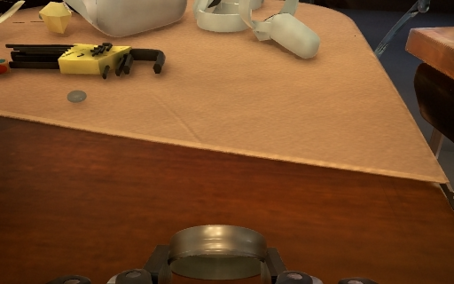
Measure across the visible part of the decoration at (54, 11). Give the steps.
Physical size: about 4.1 cm
Opposite edges: (47, 27), (59, 2)
Apparent size = sqrt((59 - 47)^2 + (27 - 2)^2) = 28 px
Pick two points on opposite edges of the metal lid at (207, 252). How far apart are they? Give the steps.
Physical size: about 3.9 cm
Opposite edges: (169, 252), (265, 252)
Apparent size = 265 - 169 = 96 px
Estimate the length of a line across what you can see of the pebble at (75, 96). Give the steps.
Physical size: about 1.8 cm
Opposite edges: (67, 96), (86, 96)
Apparent size = 86 - 67 = 19 px
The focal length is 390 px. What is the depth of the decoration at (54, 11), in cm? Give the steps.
Depth = focal length * physical size / apparent size = 390 * 4.1 / 28 = 57.1 cm
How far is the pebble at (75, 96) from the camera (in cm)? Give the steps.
Depth = focal length * physical size / apparent size = 390 * 1.8 / 19 = 36.9 cm
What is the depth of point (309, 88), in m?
0.441
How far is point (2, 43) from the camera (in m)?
0.554
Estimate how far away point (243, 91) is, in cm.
42.9
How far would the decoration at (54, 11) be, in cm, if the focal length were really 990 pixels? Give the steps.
Depth = focal length * physical size / apparent size = 990 * 4.1 / 28 = 145.0 cm
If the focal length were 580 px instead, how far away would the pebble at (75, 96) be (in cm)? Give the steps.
Depth = focal length * physical size / apparent size = 580 * 1.8 / 19 = 54.9 cm
